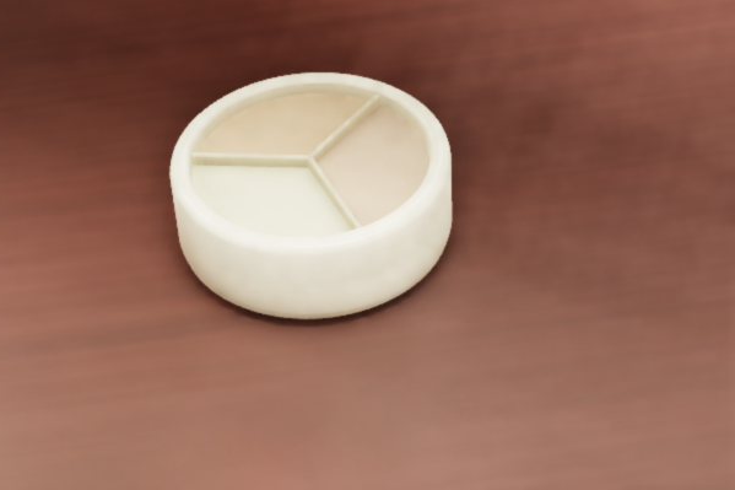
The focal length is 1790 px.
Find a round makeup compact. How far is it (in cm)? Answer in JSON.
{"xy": [358, 170], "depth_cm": 28.1}
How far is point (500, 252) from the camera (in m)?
0.289
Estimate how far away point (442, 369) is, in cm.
27.0
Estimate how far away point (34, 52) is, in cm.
34.1
